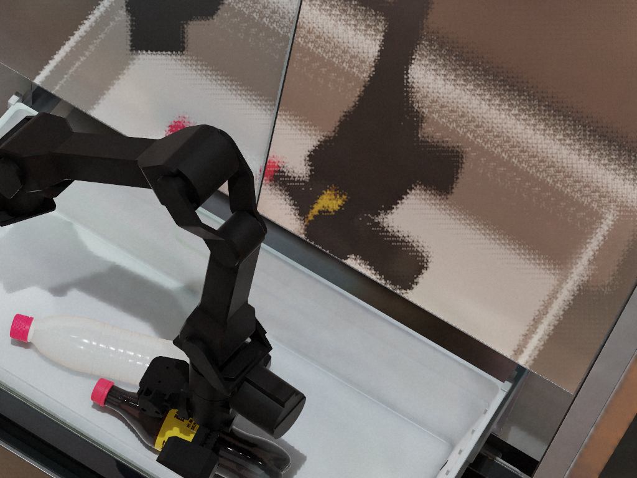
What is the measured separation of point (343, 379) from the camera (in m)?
2.43

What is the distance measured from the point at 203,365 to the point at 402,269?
0.25 meters

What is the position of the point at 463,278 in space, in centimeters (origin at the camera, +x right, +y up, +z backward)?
(15.3, -4.2, -213.5)

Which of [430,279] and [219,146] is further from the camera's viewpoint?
[430,279]

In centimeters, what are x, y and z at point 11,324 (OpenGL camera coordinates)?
(-36.7, -10.2, -240.4)

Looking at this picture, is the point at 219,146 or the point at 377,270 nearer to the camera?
the point at 219,146

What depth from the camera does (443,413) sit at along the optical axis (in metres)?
2.37

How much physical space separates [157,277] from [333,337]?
0.794 ft

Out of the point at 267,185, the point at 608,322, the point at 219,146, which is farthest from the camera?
the point at 267,185

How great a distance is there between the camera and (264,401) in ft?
6.96

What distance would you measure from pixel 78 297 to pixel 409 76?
66.8 centimetres

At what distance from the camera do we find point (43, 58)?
7.396ft

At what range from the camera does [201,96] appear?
2.15 metres

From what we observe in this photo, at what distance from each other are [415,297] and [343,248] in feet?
0.32

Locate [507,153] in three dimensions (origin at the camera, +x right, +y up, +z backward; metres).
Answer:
(0.183, 0.083, -1.942)

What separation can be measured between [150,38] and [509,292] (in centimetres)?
46.2

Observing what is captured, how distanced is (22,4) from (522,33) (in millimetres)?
643

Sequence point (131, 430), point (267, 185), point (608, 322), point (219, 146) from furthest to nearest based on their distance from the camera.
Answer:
point (131, 430)
point (267, 185)
point (608, 322)
point (219, 146)

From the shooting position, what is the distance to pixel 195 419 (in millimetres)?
2232

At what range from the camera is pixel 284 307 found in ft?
7.85

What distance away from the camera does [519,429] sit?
243.7 centimetres

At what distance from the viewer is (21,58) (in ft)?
7.48

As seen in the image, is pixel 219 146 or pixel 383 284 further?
pixel 383 284
